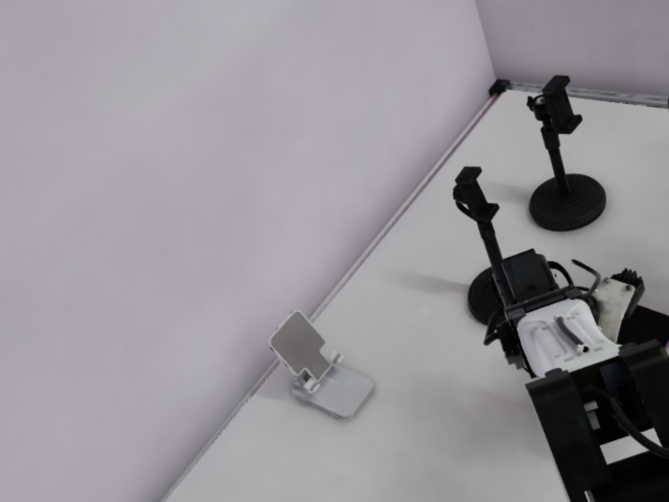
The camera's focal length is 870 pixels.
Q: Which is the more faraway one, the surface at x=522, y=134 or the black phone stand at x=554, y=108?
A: the surface at x=522, y=134
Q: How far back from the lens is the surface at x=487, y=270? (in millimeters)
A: around 1237 millimetres
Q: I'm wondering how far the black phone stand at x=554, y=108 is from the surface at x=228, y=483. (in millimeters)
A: around 653 millimetres
